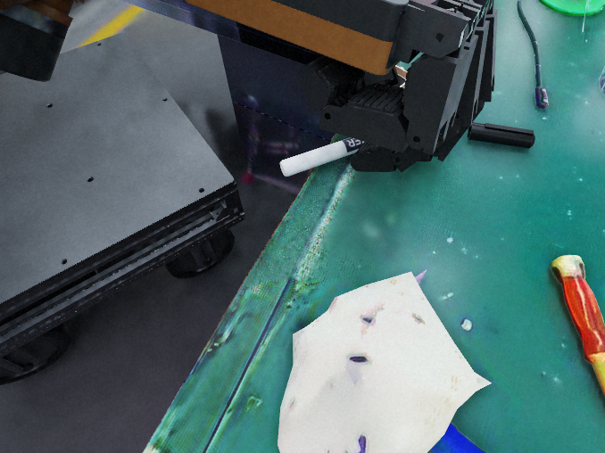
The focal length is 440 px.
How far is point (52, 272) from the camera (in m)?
0.691
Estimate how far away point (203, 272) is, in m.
1.107
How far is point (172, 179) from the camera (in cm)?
80.1
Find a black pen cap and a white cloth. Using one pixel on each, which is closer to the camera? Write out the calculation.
Black pen cap: pixel (487, 136), depth ~ 35.4 cm
White cloth: pixel (352, 381), depth ~ 23.5 cm
Depths: 23.5 < 35.4
Closer: white cloth
